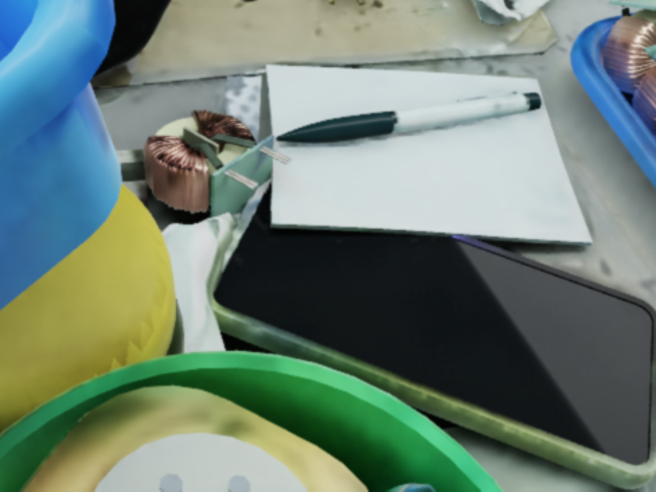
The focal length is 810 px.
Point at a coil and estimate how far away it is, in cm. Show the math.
Pixel: (209, 171)
Edges: (165, 204), (244, 125)
Size in pixels = √((244 - 165)² + (204 - 125)²) = 112 px
Physical size ≈ 4.4 cm
Depth = focal length × physical size / size in pixels = 810 × 4.4 / 112 = 31.8 cm
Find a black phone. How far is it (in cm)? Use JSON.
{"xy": [340, 300], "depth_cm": 28.5}
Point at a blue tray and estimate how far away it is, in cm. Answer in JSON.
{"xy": [624, 114], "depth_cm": 33.8}
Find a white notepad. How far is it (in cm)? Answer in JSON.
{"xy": [535, 202], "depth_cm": 33.3}
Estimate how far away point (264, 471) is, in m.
0.151
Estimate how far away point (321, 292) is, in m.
0.286
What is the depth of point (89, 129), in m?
0.112
